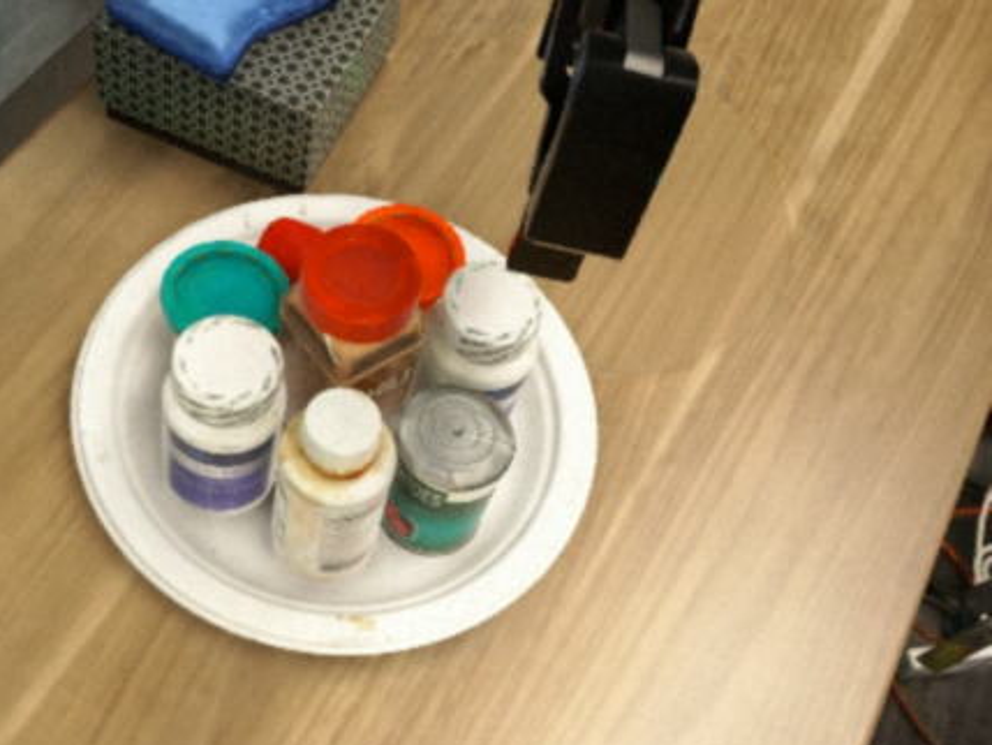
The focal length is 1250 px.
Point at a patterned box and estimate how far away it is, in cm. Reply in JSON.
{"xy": [285, 91], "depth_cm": 54.1}
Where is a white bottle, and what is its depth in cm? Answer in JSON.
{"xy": [200, 456], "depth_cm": 45.8}
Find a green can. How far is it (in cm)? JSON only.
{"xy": [465, 436], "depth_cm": 46.3}
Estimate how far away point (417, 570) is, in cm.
50.4
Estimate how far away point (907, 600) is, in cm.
53.3
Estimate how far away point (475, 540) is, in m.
0.51
